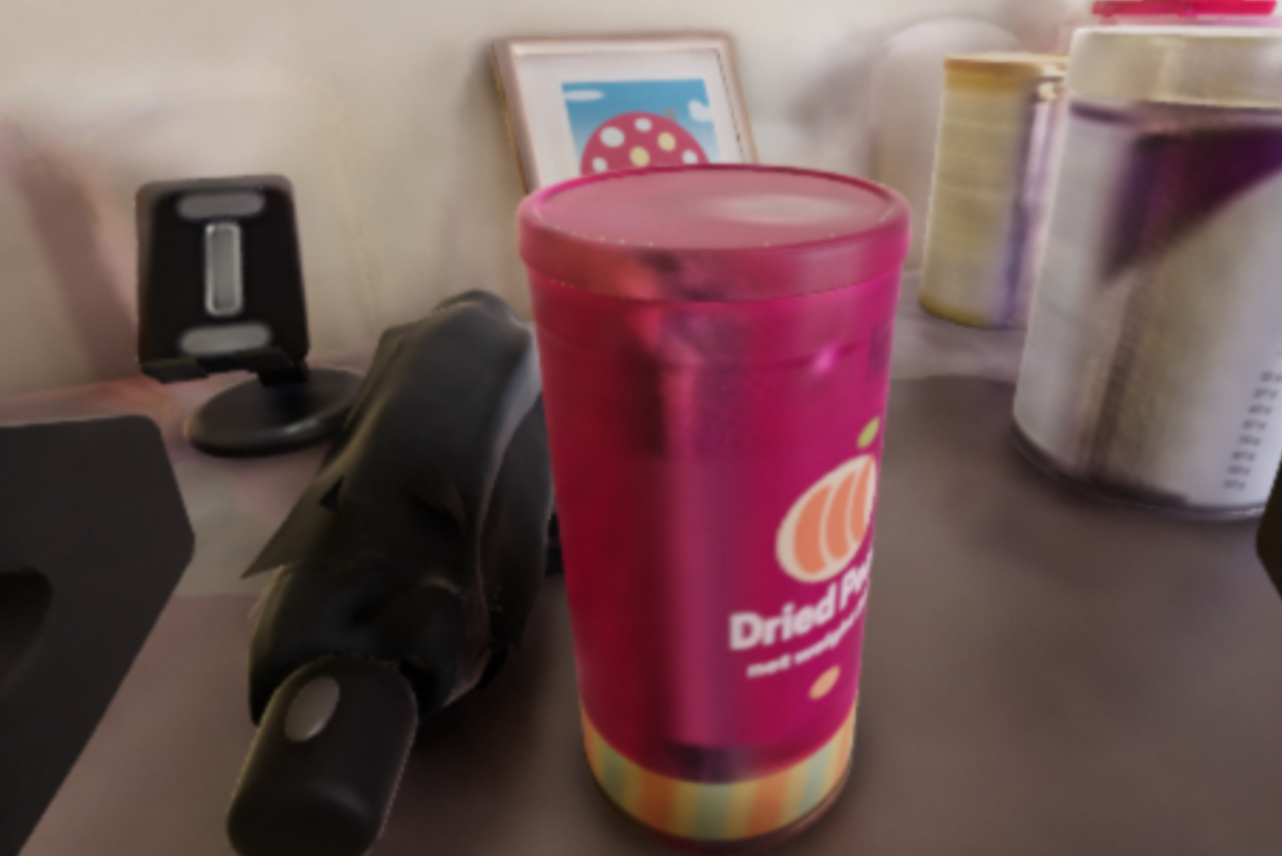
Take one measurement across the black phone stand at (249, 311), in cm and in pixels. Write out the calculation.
Physical span ≈ 13.7 cm
Edge pixels: (244, 175), (256, 457)
Span in pixels = √((256 − 244)² + (457 − 175)²) = 282 px
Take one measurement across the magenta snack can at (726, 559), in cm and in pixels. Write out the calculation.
Physical span ≈ 7.1 cm
Edge pixels: (561, 561), (869, 559)
Span in pixels = √((869 − 561)² + (561 − 559)²) = 308 px
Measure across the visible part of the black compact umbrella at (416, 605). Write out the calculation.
Physical span ≈ 7.6 cm
Edge pixels: (279, 525), (504, 656)
Span in pixels = √((504 − 279)² + (656 − 525)²) = 260 px
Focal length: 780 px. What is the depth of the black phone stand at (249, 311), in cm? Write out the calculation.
Depth = focal length × physical span ÷ span in pixels = 780 × 13.7 ÷ 282 = 37.9 cm
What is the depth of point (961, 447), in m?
0.38
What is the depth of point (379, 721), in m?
0.18
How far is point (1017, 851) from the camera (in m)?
0.20
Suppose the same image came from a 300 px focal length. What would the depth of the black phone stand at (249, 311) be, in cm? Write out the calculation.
Depth = focal length × physical span ÷ span in pixels = 300 × 13.7 ÷ 282 = 14.6 cm
